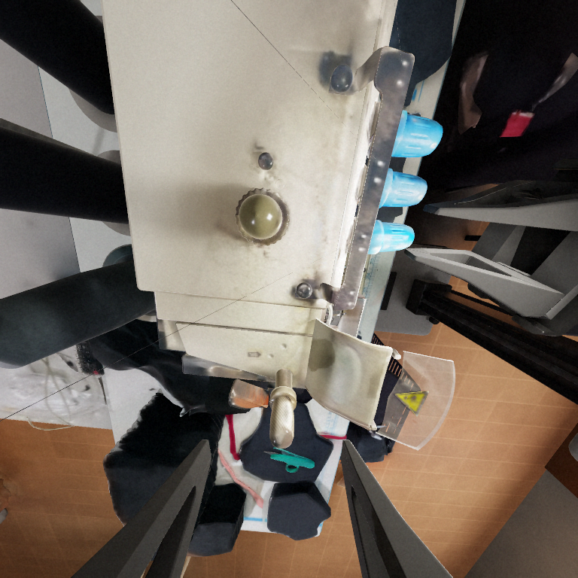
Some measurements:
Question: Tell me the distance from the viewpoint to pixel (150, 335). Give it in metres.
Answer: 0.303 m, roughly.

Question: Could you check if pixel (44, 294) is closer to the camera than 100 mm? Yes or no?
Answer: No

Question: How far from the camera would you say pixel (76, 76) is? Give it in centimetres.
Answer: Around 16.2 cm.

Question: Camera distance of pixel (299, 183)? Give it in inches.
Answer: About 3.9 in.

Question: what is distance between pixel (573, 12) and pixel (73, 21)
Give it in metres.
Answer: 0.852 m

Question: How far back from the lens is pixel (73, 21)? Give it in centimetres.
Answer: Around 14.2 cm.

